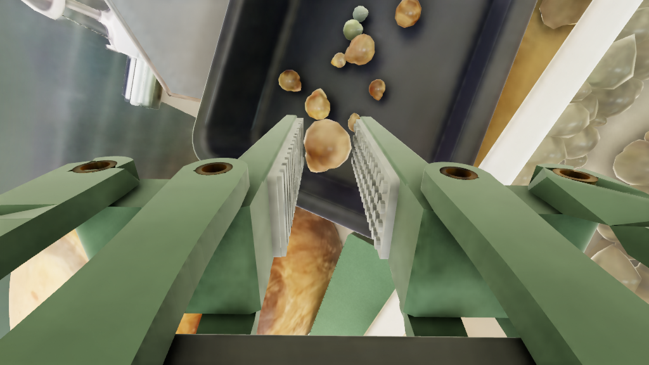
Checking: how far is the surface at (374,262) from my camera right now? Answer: 30.5 inches, roughly.
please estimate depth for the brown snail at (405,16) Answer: 8.6 inches from the camera.
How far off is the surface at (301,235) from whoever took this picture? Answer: The camera is 37.4 inches from the surface at (301,235).
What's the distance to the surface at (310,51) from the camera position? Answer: About 10.9 inches from the camera.
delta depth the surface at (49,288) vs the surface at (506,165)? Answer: My estimate is 19.1 inches.
